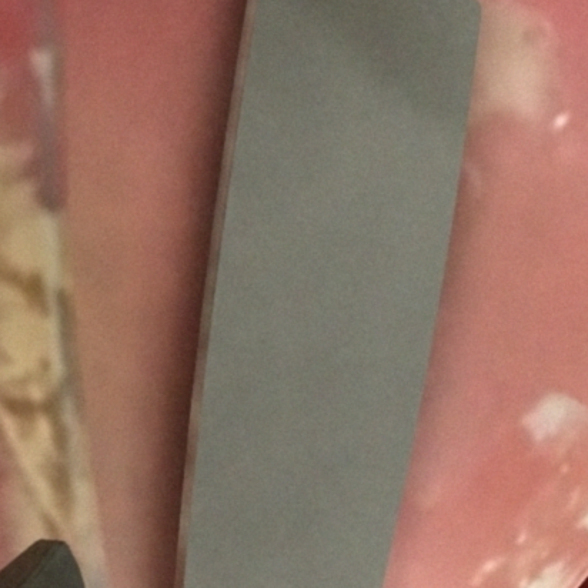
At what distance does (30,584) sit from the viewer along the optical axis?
88 mm

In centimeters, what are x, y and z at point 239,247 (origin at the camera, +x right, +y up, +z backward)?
(-1.2, 1.0, -14.7)

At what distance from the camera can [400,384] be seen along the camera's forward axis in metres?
0.161

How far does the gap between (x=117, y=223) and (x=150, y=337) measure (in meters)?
0.029

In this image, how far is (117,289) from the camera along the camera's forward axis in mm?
165

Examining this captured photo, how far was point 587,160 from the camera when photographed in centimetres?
18.6

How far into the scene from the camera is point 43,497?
0.565 ft

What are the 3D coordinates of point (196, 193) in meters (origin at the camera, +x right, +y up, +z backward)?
(-0.023, 0.024, -0.165)

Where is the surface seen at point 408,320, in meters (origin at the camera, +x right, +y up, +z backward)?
(0.026, -0.006, -0.159)

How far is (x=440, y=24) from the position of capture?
146 mm

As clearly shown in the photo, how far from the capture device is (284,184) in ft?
0.478

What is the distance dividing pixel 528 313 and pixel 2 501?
15.4 cm

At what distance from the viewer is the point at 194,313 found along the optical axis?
0.171m

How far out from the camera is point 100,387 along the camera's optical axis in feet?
0.556

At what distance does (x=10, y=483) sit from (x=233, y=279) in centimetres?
8.5

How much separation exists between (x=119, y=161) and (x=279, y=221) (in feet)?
0.141
